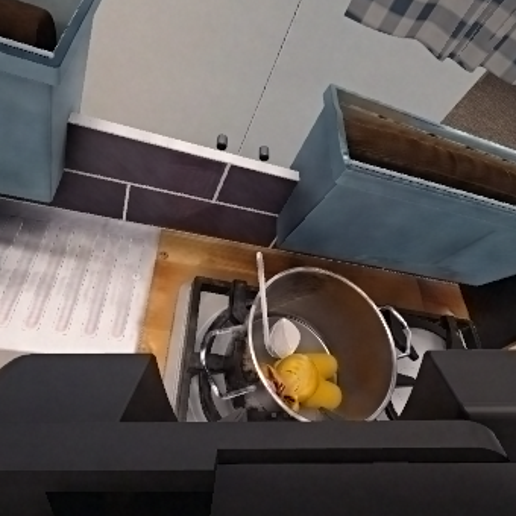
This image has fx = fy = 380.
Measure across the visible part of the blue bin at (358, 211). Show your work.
Real size ~ 12.7 cm
Edges: (431, 277), (481, 138)
Size in the image = sqrt((481 - 431)**2 + (277 - 138)**2) = 148 px
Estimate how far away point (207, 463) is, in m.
0.035
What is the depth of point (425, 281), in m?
0.414
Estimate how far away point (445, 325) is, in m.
0.349
